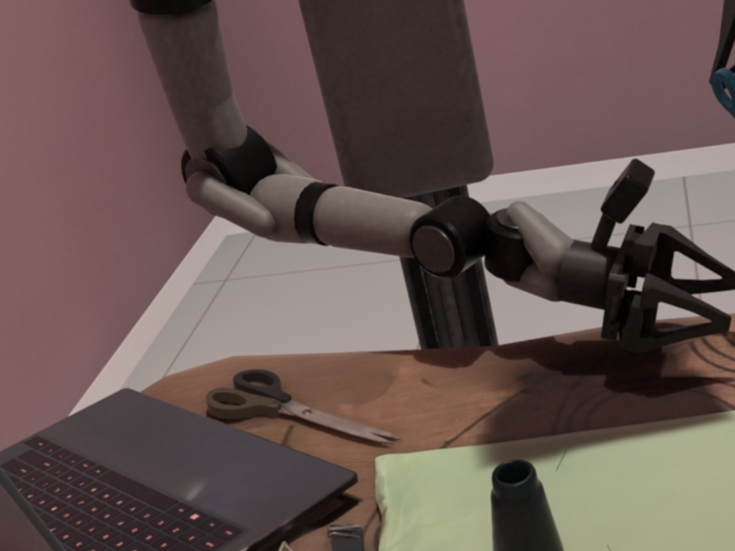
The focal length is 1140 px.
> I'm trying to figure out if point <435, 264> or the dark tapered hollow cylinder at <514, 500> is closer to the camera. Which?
dark tapered hollow cylinder at <514, 500>
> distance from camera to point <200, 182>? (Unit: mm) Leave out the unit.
1174
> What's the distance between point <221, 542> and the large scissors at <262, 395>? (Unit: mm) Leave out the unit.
245
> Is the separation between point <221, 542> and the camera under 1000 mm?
yes
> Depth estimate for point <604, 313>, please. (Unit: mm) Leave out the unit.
961
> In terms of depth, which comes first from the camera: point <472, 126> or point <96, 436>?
point <96, 436>
